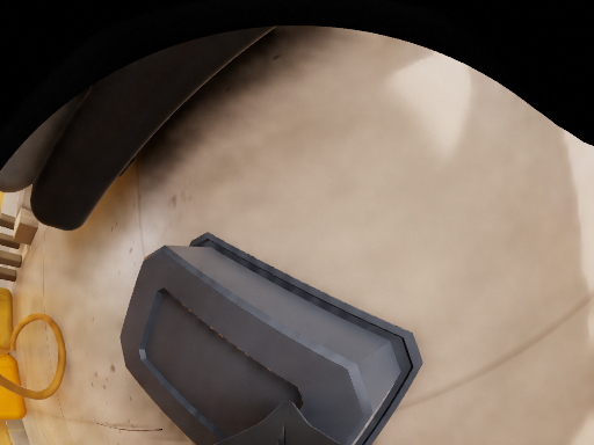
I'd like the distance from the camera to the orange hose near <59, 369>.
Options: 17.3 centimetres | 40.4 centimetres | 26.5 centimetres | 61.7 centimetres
26.5 centimetres
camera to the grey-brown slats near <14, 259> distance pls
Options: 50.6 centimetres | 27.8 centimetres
50.6 centimetres
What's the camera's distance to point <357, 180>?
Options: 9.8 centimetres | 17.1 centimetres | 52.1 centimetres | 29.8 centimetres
17.1 centimetres
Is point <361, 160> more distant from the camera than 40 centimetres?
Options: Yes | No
No
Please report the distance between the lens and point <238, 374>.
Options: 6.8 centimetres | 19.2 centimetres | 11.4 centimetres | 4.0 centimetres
11.4 centimetres
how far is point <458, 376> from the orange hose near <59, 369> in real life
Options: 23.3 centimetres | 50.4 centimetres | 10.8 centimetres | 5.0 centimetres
50.4 centimetres
